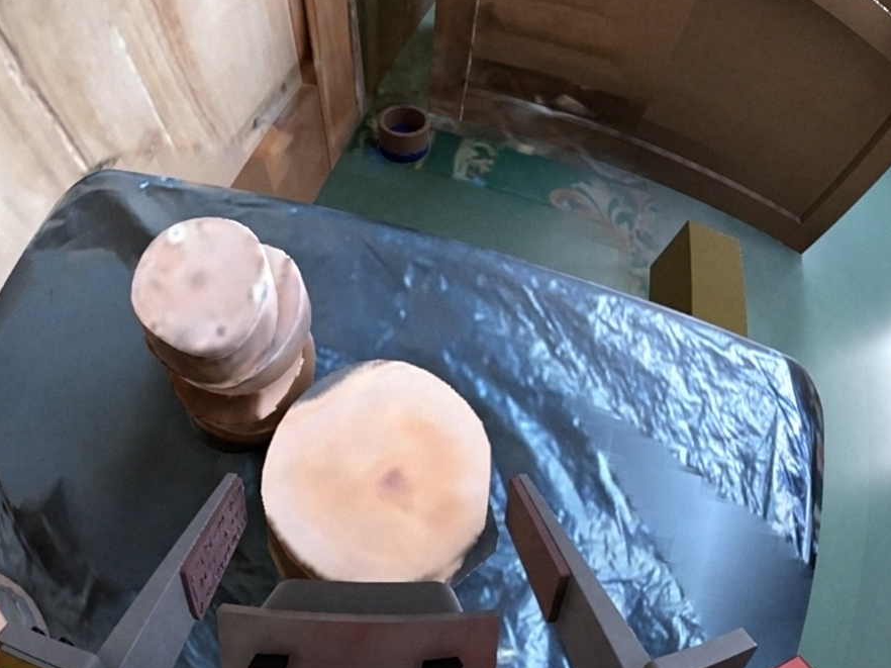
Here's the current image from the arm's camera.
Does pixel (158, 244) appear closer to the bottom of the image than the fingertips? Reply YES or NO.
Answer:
NO.
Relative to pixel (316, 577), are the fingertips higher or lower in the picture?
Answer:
Higher.
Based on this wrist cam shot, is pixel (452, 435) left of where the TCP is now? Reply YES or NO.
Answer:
NO.
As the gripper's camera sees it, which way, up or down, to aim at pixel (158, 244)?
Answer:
Up.
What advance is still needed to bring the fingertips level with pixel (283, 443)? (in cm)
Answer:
0.6 centimetres.
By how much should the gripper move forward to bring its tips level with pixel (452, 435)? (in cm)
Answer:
0.7 centimetres.
